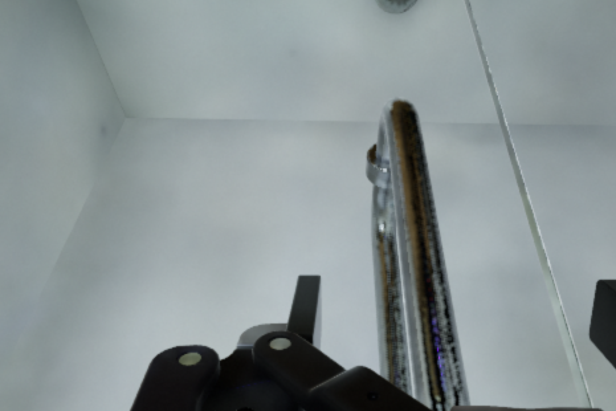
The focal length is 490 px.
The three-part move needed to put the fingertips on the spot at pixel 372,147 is 1.7 centimeters left, 1.8 centimeters up and 17.1 centimeters forward.
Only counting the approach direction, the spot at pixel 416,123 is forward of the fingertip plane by 10.3 centimeters.
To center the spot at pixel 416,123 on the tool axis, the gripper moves 0.2 centimeters right and 4.3 centimeters up.
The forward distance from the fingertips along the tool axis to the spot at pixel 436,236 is 4.2 centimeters.
